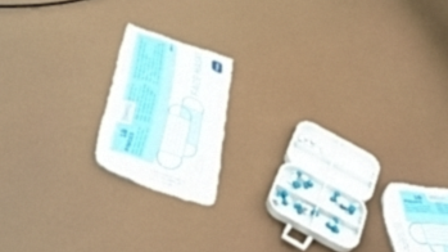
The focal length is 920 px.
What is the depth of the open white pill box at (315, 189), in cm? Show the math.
Actual size ≈ 11.5 cm
Endpoints: (277, 174), (365, 210)
Apparent size = √((365 − 277)² + (210 − 174)²) = 95 px
Depth = focal length × actual size ÷ apparent size = 920 × 11.5 ÷ 95 = 111.4 cm
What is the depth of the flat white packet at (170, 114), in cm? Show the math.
Actual size ≈ 14.7 cm
Endpoints: (108, 99), (223, 128)
Apparent size = √((223 − 108)² + (128 − 99)²) = 119 px
Depth = focal length × actual size ÷ apparent size = 920 × 14.7 ÷ 119 = 113.6 cm
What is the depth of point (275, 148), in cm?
114.1
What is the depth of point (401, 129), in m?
1.241
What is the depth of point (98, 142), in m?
1.051
